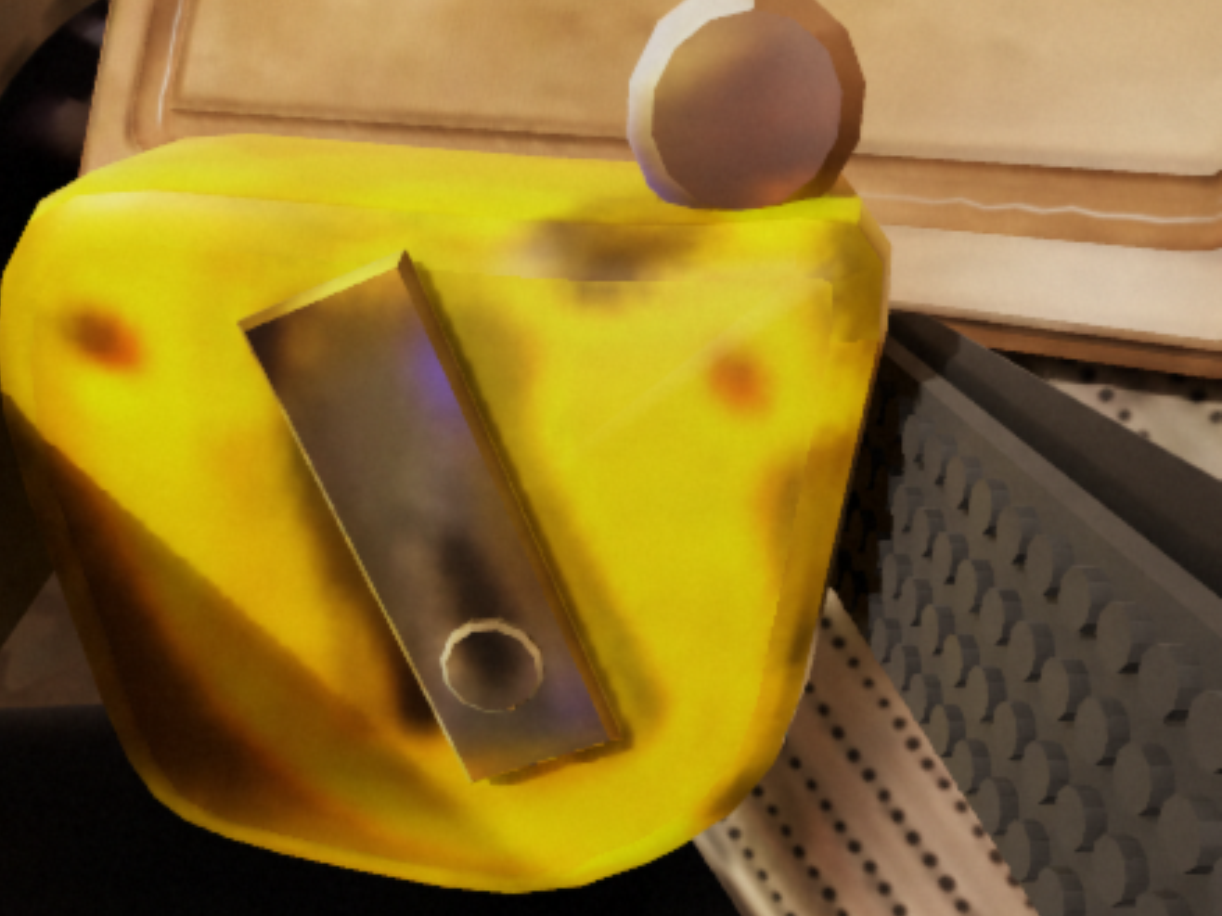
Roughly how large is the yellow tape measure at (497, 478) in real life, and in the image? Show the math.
Physical size ≈ 5.7 cm
Edge pixels: (67, 605), (878, 366)
Apparent size = √((878 − 67)² + (605 − 366)²) = 845 px
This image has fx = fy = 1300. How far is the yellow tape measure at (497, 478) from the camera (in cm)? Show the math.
Depth = focal length × physical size ÷ apparent size = 1300 × 5.7 ÷ 845 = 8.8 cm
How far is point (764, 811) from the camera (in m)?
0.224
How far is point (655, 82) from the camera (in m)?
0.075
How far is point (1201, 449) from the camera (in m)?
0.193
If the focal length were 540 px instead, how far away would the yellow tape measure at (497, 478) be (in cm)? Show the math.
Depth = focal length × physical size ÷ apparent size = 540 × 5.7 ÷ 845 = 3.6 cm
